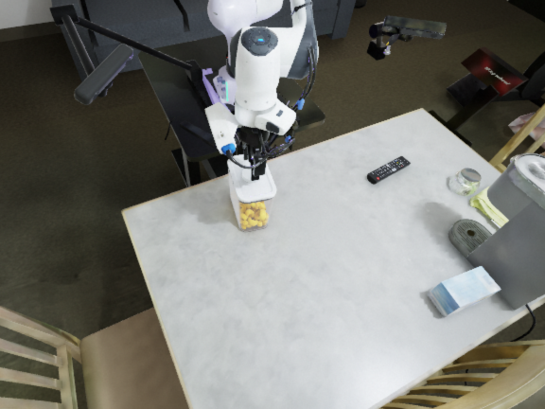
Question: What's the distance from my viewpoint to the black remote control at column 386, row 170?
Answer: I'd say 117.7 centimetres.

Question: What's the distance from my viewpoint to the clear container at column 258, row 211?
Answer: Looks like 93.5 centimetres.

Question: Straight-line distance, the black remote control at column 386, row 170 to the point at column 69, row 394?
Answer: Somewhere around 115.8 centimetres.

